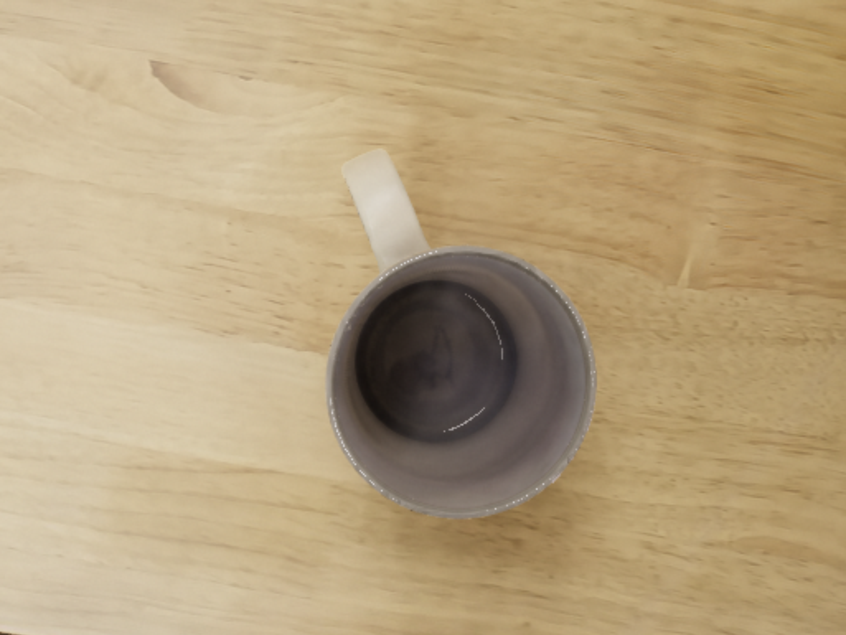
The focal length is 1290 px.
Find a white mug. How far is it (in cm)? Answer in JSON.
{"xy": [447, 390], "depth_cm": 51.6}
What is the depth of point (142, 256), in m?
0.518
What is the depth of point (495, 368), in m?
0.516
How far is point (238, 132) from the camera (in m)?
0.510
